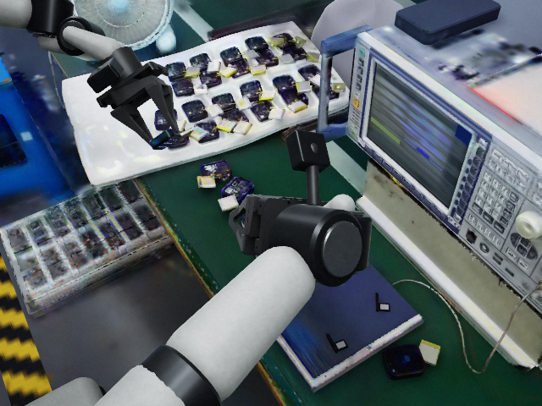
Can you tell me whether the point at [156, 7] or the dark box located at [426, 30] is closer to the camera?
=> the dark box located at [426, 30]
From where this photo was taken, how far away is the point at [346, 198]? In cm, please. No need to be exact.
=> 53 cm
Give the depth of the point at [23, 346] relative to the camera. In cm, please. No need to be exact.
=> 156 cm
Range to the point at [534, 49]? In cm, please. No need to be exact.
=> 70 cm
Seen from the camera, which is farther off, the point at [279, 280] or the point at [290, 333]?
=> the point at [290, 333]
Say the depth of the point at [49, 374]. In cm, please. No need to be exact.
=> 150 cm
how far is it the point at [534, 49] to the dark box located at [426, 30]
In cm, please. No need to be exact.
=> 14 cm
